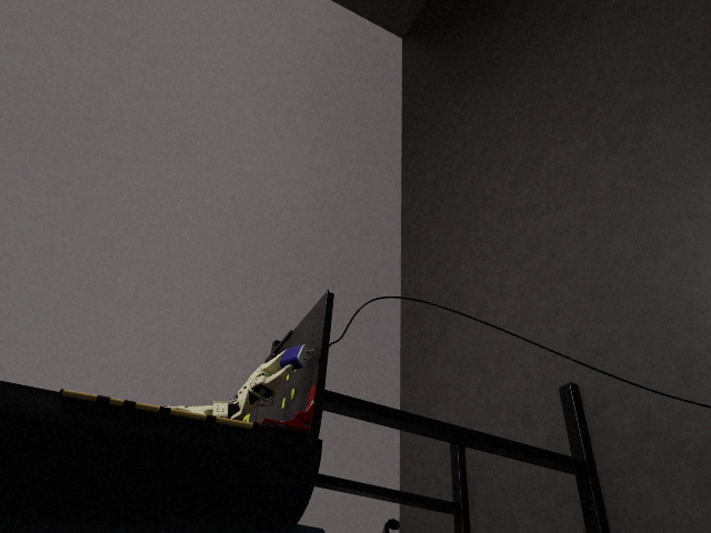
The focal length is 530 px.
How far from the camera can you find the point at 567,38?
1.928 meters

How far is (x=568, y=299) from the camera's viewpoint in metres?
1.489

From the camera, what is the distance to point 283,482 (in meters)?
0.861

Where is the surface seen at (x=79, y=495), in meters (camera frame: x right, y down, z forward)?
(-0.396, 0.329, 0.763)

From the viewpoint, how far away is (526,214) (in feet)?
5.904

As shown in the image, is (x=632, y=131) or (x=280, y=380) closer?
(x=280, y=380)

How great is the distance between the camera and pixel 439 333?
2.054 metres

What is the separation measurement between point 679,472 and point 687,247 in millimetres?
489

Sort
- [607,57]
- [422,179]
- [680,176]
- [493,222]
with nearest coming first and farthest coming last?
[680,176], [607,57], [493,222], [422,179]

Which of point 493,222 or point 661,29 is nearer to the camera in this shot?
point 661,29

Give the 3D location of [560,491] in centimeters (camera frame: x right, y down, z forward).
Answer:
(50.0, 54.9, 129.8)

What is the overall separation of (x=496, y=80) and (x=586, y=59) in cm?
57.6

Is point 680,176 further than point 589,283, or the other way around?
point 589,283

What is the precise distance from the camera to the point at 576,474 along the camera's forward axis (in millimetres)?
1237

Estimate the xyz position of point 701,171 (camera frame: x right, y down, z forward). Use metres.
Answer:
(0.804, -0.221, 1.236)

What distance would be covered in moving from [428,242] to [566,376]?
109.8 cm

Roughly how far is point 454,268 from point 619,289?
2.688 ft

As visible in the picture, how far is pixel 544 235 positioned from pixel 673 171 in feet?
1.420

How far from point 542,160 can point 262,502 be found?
4.750ft

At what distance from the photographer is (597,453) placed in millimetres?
1240

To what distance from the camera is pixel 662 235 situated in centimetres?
127.4

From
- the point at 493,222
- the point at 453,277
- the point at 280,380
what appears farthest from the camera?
the point at 453,277

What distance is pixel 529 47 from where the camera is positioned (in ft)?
7.071
